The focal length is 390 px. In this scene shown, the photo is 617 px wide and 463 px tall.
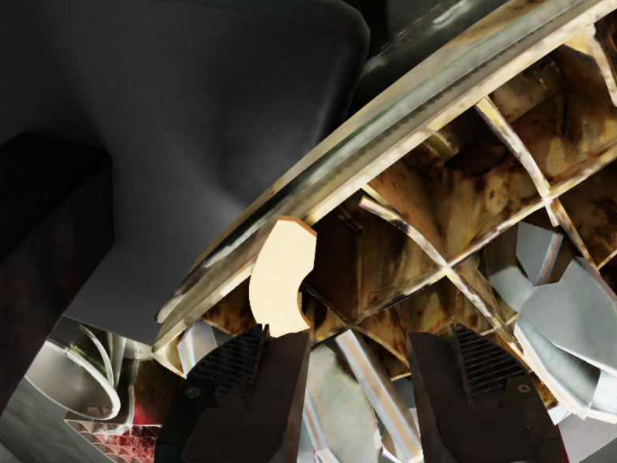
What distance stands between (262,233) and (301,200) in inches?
1.34

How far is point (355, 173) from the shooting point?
189mm

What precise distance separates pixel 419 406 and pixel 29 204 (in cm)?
36.7

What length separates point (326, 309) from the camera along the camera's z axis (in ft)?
0.920

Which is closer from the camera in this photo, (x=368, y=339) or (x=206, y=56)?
(x=368, y=339)

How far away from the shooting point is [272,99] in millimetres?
377

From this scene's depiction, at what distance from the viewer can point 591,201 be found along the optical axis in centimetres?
23.6

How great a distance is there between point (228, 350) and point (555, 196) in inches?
6.94

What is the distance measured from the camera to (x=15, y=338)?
0.289 meters

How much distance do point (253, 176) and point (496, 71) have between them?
30.9cm

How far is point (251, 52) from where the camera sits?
13.90 inches

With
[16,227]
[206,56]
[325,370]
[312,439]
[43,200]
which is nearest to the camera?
[312,439]

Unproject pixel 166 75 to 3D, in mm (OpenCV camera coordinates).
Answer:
(-151, -163, 372)

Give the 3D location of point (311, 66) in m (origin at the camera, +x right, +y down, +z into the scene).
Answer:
(0.000, -0.158, 0.356)

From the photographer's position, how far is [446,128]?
274 millimetres

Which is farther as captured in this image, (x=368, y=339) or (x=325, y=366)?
(x=368, y=339)

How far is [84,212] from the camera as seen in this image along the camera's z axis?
394 mm
